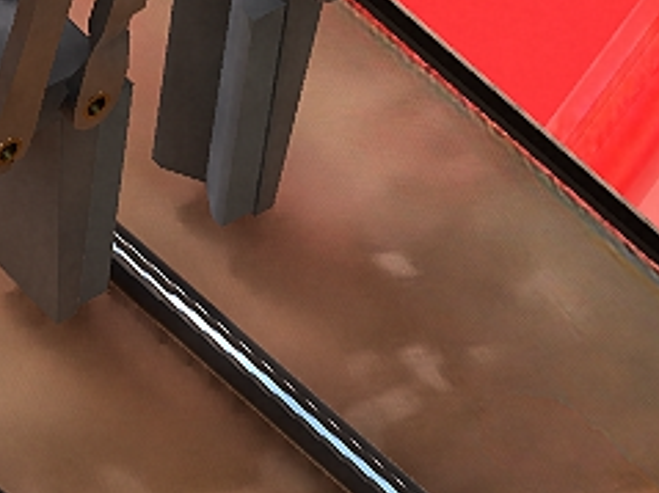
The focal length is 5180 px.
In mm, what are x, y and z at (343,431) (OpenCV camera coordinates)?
(2, 33, 936)

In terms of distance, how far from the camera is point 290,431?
93.9 cm

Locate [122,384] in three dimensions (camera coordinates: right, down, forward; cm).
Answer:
(-3.8, 2.5, 95.2)

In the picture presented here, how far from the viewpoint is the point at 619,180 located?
1338 millimetres

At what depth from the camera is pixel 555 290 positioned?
38.58 inches

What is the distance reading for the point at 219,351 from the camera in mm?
948

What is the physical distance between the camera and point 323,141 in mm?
999

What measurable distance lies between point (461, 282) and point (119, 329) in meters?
0.07

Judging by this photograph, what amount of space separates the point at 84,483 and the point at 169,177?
7.8cm

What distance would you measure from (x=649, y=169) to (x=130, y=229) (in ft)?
1.28

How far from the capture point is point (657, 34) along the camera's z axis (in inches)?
54.23

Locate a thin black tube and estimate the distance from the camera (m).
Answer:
(304, 408), 0.939 m

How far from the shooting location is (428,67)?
1015 mm

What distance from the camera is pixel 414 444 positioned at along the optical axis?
95.1 cm

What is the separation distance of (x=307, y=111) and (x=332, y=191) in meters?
0.02
